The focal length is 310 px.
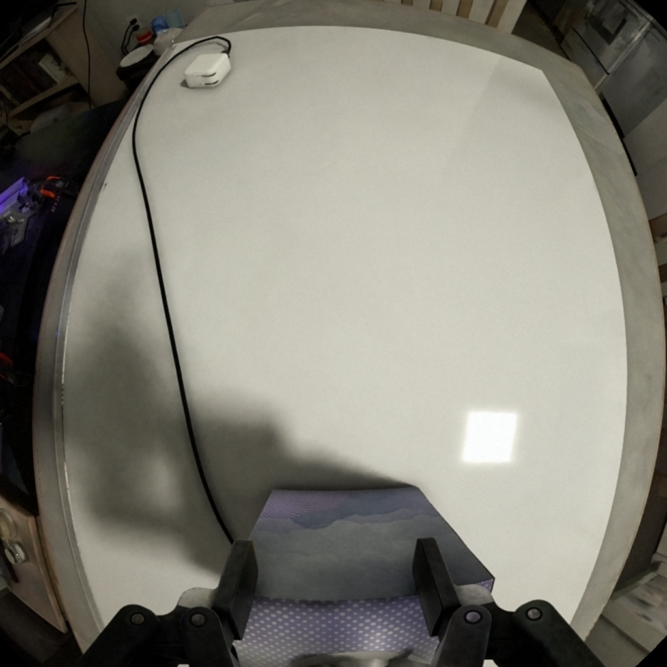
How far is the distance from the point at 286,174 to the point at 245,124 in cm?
8.6

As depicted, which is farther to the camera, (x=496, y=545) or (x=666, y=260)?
(x=666, y=260)

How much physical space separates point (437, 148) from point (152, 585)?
0.516 meters

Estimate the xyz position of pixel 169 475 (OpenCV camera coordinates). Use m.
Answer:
(-0.137, 0.118, 0.214)

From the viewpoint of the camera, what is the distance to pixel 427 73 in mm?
273

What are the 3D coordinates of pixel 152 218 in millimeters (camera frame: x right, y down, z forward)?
(-169, -108, 243)

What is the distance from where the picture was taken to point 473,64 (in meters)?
0.280

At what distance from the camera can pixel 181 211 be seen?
0.799 feet

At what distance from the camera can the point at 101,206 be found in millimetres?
244

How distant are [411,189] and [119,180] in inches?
11.82

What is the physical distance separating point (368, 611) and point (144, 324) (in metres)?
0.254

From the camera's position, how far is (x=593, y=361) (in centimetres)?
22.8

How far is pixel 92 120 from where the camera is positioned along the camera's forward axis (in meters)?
0.308

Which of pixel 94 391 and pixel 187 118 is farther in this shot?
pixel 187 118

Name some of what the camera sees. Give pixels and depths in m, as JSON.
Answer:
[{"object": "white charger", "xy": [200, 74], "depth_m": 0.244}, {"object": "black charging cable", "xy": [176, 354], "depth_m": 0.224}]

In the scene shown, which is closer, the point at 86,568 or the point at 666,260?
the point at 86,568

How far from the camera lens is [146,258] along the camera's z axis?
0.779ft

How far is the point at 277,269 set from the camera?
0.237m
